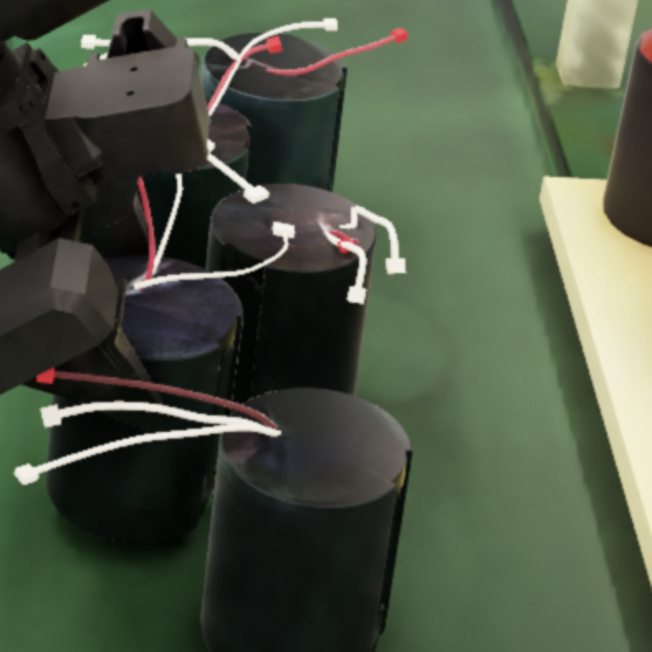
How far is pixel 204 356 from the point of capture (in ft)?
2.714

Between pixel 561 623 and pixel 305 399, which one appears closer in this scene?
pixel 305 399

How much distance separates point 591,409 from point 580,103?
287 mm

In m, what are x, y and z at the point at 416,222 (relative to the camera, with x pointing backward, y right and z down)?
(-1.137, 0.050, -0.058)

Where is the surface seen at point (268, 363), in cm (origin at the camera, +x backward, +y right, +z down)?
(-92.6, -2.6, 1.7)

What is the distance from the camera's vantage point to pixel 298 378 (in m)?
0.932

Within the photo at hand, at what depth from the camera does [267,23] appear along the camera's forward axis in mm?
1322

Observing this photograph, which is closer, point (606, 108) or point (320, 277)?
point (320, 277)

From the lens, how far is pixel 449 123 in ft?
4.060

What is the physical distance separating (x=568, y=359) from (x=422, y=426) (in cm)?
10.2

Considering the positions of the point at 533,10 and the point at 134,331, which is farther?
the point at 533,10

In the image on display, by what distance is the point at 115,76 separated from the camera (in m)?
0.798

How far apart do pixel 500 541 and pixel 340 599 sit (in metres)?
0.142

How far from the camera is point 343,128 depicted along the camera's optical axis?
1218mm

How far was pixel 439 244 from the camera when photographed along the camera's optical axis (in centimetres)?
112.1

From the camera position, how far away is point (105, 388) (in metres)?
0.809

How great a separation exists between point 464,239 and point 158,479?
1.082 ft
